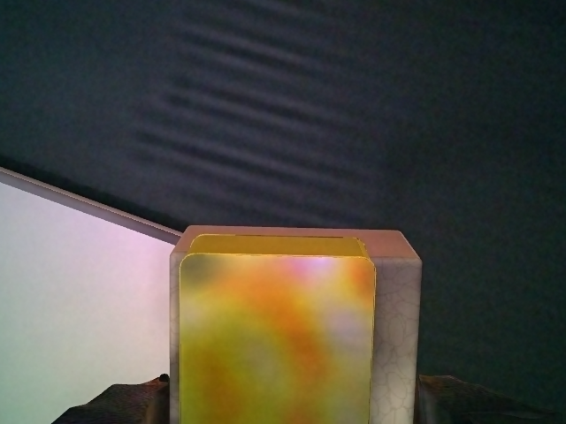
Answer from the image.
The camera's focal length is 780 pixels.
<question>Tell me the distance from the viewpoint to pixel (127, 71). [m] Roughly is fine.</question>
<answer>0.19</answer>
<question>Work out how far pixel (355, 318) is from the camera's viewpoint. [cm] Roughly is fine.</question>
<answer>11</answer>
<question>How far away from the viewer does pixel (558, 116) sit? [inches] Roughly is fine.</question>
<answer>8</answer>
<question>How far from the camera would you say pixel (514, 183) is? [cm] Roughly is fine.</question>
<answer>20</answer>
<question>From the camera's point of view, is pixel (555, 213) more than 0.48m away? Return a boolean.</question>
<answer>False</answer>
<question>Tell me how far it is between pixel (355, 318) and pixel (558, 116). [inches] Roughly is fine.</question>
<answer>4</answer>
